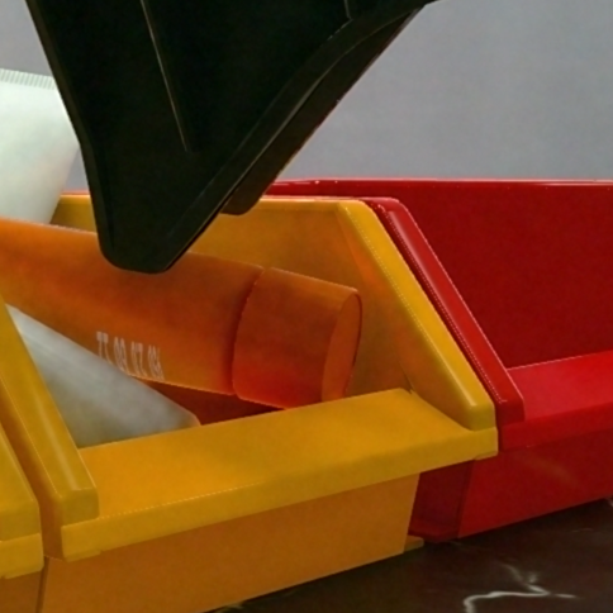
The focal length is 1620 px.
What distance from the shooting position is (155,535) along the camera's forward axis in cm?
28.9

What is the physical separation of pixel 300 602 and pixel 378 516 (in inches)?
1.26

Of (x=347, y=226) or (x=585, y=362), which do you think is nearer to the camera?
(x=347, y=226)

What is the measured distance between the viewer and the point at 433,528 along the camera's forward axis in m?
0.383

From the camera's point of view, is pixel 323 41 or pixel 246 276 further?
pixel 246 276

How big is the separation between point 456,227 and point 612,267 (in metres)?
0.060

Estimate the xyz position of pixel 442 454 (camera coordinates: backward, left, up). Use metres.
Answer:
(-0.344, -0.029, -0.031)

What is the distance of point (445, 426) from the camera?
35.0 cm

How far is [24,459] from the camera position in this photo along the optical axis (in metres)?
0.278

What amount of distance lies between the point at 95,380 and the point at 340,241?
6.8 centimetres

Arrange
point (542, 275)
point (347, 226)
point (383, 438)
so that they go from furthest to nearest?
point (542, 275)
point (347, 226)
point (383, 438)

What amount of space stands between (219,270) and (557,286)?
158 millimetres

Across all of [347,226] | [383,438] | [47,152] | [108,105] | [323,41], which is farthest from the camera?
[47,152]

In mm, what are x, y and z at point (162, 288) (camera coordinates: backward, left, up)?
(-349, 31, 4)

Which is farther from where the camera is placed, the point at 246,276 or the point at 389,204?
the point at 389,204

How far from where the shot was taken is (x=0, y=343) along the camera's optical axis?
0.944ft

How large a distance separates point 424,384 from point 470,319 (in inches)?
0.85

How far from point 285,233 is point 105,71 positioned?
8.5 cm

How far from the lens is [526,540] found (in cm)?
38.1

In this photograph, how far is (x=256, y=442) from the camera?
1.050 feet

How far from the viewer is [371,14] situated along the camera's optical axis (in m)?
0.272

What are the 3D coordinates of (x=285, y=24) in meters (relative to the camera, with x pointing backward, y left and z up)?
(-0.295, 0.004, 0.051)

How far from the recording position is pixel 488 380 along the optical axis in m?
0.360
